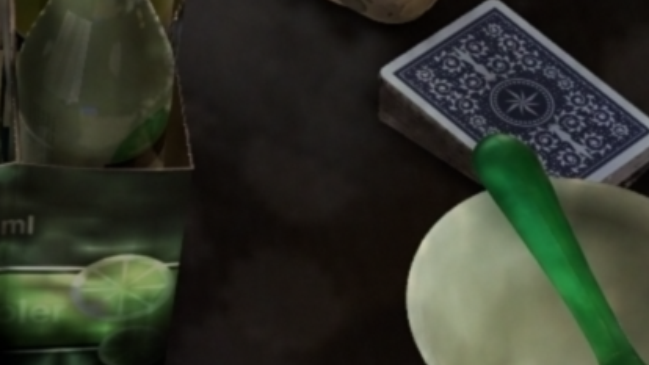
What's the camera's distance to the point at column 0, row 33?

The depth is 107.4 cm.

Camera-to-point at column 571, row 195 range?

I'd say 111.9 cm.

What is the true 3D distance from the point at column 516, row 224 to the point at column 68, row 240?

~14.9 cm

